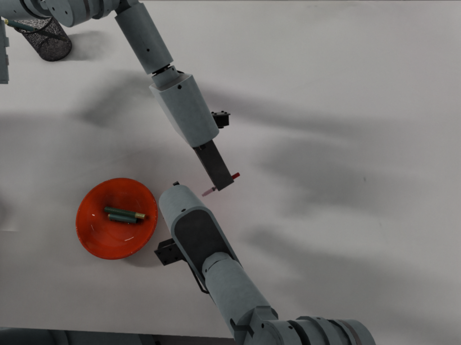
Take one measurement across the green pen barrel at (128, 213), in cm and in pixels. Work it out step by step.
True size ≈ 8.6 cm
Endpoints: (104, 208), (146, 217)
Size in the image = √((146 − 104)² + (217 − 208)²) = 43 px
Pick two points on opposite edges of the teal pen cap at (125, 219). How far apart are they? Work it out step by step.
True size ≈ 5.8 cm
Endpoints: (107, 216), (137, 221)
Size in the image = √((137 − 107)² + (221 − 216)²) = 30 px
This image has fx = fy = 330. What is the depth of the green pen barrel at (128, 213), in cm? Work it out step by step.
Distance from the camera = focal length × true size / size in the image = 330 × 8.6 / 43 = 66.0 cm
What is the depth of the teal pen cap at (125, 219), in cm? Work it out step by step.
Distance from the camera = focal length × true size / size in the image = 330 × 5.8 / 30 = 63.8 cm
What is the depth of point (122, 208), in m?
0.659
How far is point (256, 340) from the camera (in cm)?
26.0
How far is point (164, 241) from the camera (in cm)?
43.9
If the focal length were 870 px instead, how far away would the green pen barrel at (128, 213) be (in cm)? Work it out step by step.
Distance from the camera = focal length × true size / size in the image = 870 × 8.6 / 43 = 174.0 cm
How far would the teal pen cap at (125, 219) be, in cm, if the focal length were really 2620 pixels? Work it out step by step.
Distance from the camera = focal length × true size / size in the image = 2620 × 5.8 / 30 = 506.5 cm
